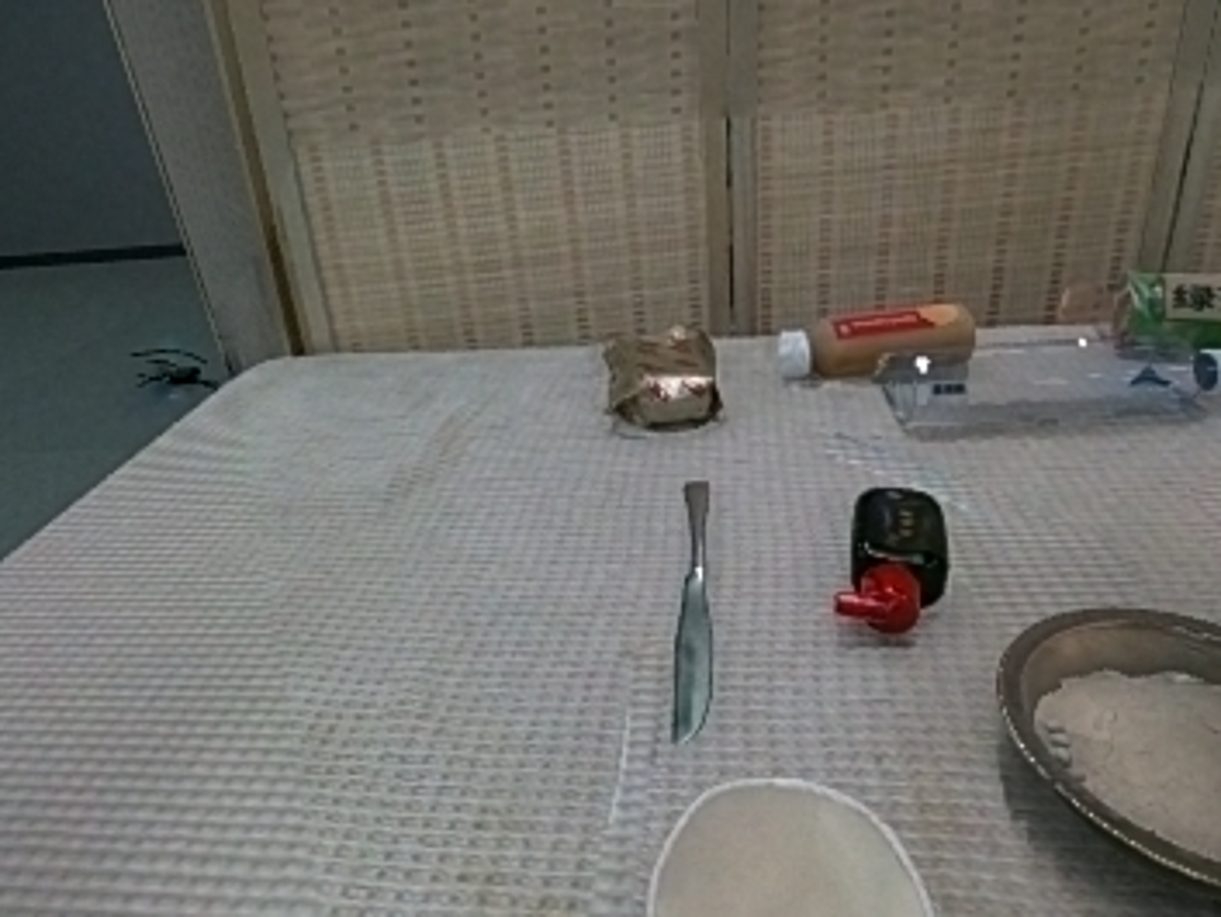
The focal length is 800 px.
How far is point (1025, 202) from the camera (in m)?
0.86
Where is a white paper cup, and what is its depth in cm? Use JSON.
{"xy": [814, 915], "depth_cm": 26.1}
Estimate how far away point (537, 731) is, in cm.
37.6
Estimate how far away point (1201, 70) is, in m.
0.80
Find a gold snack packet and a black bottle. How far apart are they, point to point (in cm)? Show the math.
Gold snack packet: pixel (676, 403), depth ~ 62.4 cm
Black bottle: pixel (904, 524), depth ~ 43.9 cm
Offset across the image ~ 12.5 cm
Depth offset = 62.4 - 43.9 = 18.5 cm
Straight-line distance = sqrt(offset across the image**2 + depth offset**2) = sqrt(12.5**2 + 18.5**2) = 22.3 cm
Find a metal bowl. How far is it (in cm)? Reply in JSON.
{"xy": [1150, 641], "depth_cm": 35.3}
